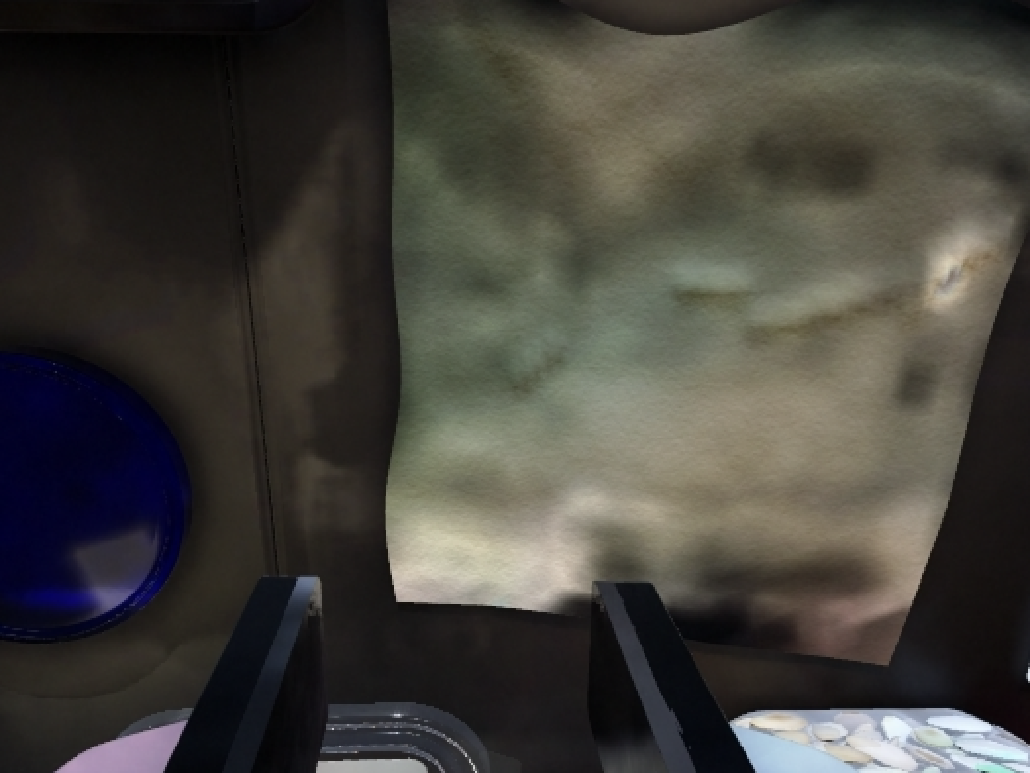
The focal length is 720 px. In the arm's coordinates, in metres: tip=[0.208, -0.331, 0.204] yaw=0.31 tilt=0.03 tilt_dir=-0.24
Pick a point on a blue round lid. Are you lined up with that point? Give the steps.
Blue round lid: pixel (63, 513)
Spot straight below the gripper: (442, 400)
Error right in the image ≈ -0.106 m
Error up in the image ≈ -0.030 m
Image right, in the arm's axes = (cos(yaw), sin(yaw)) = (cos(0.31), sin(0.31)) = (0.952, 0.305)
Image up, in the arm's axes = (-sin(yaw), cos(yaw)) = (-0.305, 0.952)
Move = error right × image right + error up × image up = -0.106 × (0.952, 0.305) + (-0.030) × (-0.305, 0.952) = (-0.092, -0.061) m
New position = tip + move = (0.208, -0.331) + (-0.092, -0.061) = (0.116, -0.392) m
Distance to move = √((-0.092)² + (-0.061)²) = 0.110 m
Lined up (within 0.02 m)? 0.110 ≥ 0.02, so no
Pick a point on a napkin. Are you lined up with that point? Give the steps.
Napkin: pixel (638, 214)
Spot straight below the gripper: (442, 400)
Error right in the image ≈ 0.052 m
Error up in the image ≈ 0.051 m
Image right, in the arm's axes = (cos(yaw), sin(yaw)) = (cos(0.31), sin(0.31)) = (0.952, 0.305)
Image up, in the arm's axes = (-sin(yaw), cos(yaw)) = (-0.305, 0.952)
Move = error right × image right + error up × image up = 0.052 × (0.952, 0.305) + 0.051 × (-0.305, 0.952) = (0.034, 0.064) m
New position = tip + move = (0.208, -0.331) + (0.034, 0.064) = (0.242, -0.267) m
Distance to move = √(0.034² + 0.064²) = 0.072 m
Lined up (within 0.02 m)? 0.072 ≥ 0.02, so no
